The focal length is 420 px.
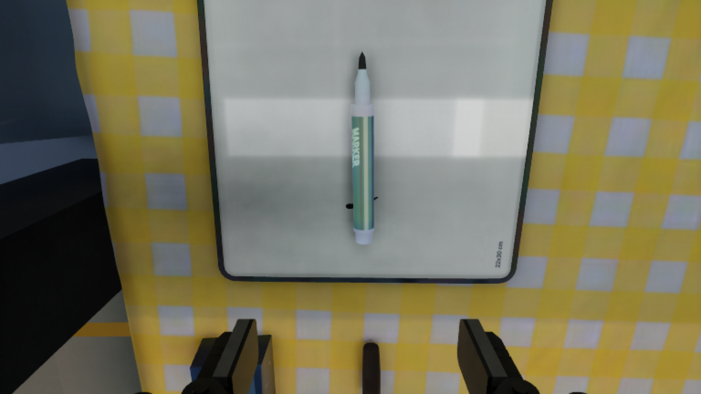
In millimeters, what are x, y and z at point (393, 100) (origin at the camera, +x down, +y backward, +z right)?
(-66, -291, 30)

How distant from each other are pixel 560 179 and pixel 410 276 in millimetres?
133

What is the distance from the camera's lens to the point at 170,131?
0.989 ft

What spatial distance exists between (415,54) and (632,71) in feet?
0.495

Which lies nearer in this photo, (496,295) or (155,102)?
(155,102)

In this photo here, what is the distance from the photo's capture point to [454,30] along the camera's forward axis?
279 millimetres

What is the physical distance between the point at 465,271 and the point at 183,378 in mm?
253

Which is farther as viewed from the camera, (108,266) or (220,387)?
(108,266)

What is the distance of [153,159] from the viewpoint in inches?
12.08

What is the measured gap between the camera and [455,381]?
1.188 feet

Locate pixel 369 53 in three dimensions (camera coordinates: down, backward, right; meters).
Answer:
(-0.096, -0.282, 0.012)

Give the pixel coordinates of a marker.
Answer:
[360, 159]

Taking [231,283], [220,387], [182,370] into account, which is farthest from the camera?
[182,370]

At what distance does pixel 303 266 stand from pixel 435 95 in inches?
6.29

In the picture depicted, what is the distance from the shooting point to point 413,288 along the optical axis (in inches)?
13.27

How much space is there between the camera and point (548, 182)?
31.3 centimetres

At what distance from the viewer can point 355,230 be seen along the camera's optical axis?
0.305 meters

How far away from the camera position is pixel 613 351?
13.96 inches
